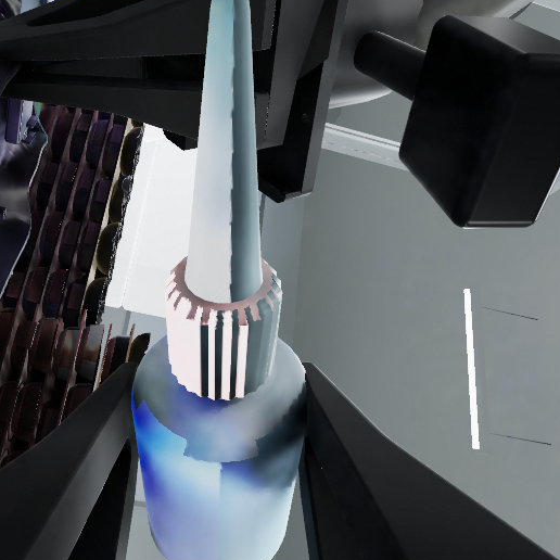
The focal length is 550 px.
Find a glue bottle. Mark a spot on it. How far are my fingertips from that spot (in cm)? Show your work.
Where the fingertips would meet: pixel (218, 385), depth: about 11.4 cm
Glue bottle: pixel (236, 455), depth: about 8.9 cm
Forward = object depth - fingertip depth = 8.9 - 11.4 = -2.5 cm
Right of the fingertips: about 0.3 cm
Down from the fingertips: about 0.6 cm
Distance = sqrt(forward^2 + right^2 + down^2) = sqrt((-2.5)^2 + 0.3^2 + 0.6^2) = 2.6 cm
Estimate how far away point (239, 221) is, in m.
0.07
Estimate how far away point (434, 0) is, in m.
0.19
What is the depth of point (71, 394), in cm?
85.3
